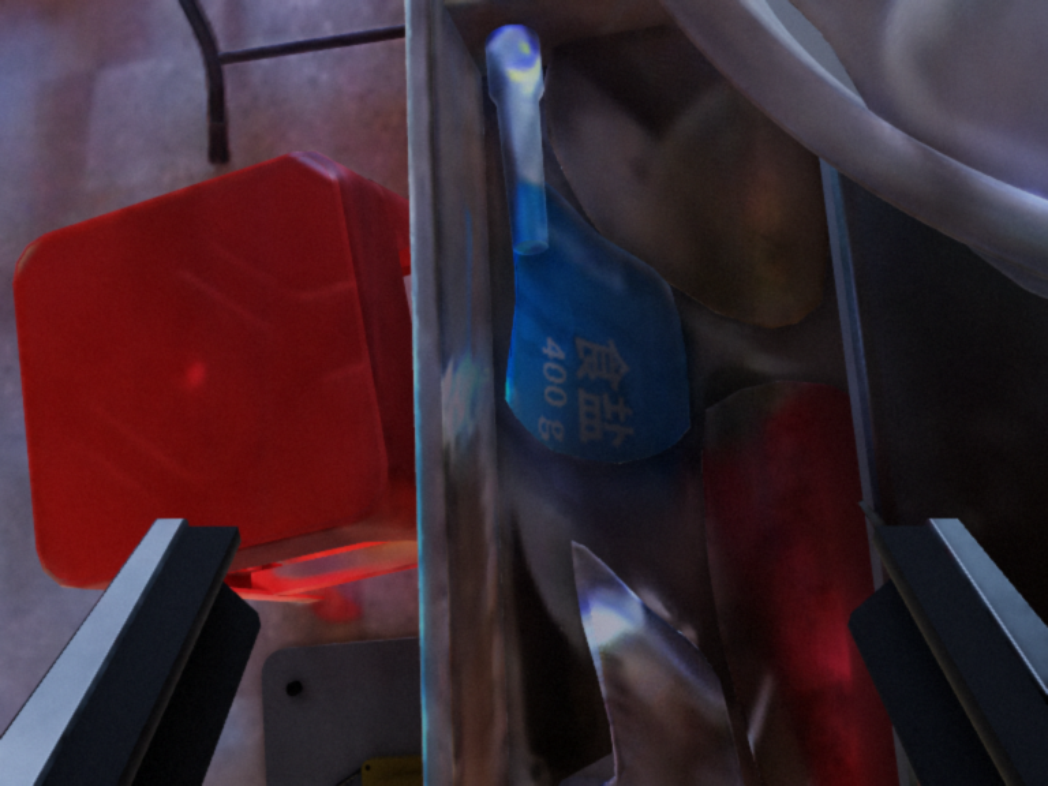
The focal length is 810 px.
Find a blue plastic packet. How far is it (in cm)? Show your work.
Position in the image: (572, 389)
Edge pixels: (597, 233), (597, 460)
Size in pixels = 460 − 233 = 227 px
Actual size ≈ 10.5 cm
Depth = focal length × actual size / size in pixels = 810 × 10.5 / 227 = 37.5 cm
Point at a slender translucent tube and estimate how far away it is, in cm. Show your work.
Position in the image: (523, 182)
Edge pixels: (511, 24), (530, 255)
Size in pixels = √((530 − 511)² + (255 − 24)²) = 232 px
Actual size ≈ 10.9 cm
Depth = focal length × actual size / size in pixels = 810 × 10.9 / 232 = 38.1 cm
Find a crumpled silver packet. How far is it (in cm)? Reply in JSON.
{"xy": [681, 732], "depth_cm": 32.5}
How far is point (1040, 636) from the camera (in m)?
0.10
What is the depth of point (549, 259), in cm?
37.2
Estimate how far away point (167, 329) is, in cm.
58.2
